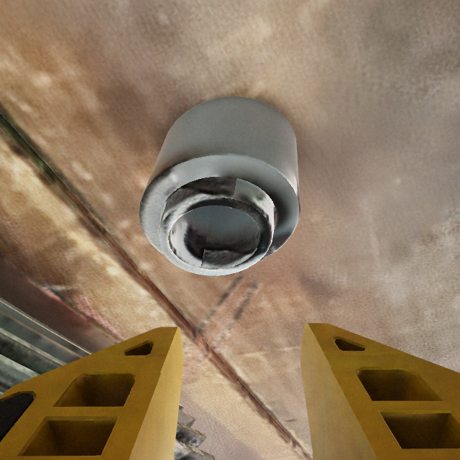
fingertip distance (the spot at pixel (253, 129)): 10.7 cm
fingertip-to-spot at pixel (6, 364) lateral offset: left: 11.3 cm
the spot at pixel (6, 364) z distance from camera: 21.1 cm
